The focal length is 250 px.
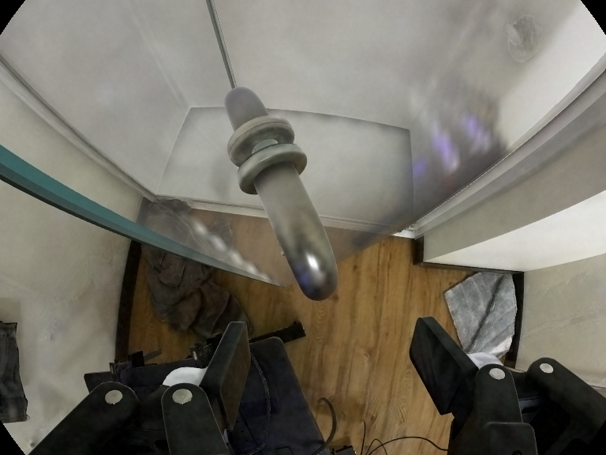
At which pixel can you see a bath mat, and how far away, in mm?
[481, 323], 1118 mm

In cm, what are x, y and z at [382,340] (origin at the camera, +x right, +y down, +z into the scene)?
(40.3, 57.2, 112.5)

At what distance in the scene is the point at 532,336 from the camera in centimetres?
89.2

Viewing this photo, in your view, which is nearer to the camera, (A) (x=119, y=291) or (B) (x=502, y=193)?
(B) (x=502, y=193)

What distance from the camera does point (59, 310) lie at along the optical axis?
619 mm

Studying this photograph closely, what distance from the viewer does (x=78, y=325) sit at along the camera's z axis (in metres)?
0.722

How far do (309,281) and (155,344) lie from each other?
144.1 cm

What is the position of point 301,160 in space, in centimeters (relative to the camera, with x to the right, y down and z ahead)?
(-0.1, -2.8, 10.2)

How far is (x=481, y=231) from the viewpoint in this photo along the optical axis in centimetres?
68.1

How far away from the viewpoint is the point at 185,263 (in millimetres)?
1125

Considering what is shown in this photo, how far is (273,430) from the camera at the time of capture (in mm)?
391

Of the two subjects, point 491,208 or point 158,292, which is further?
point 158,292

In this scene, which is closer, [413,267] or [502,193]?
[502,193]

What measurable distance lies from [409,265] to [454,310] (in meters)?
0.390

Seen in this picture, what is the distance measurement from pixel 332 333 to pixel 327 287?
1.155 meters

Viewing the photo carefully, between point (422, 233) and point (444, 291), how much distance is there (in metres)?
0.366

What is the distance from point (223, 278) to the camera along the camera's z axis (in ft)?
3.947

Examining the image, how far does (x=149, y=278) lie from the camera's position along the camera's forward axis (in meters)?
1.160
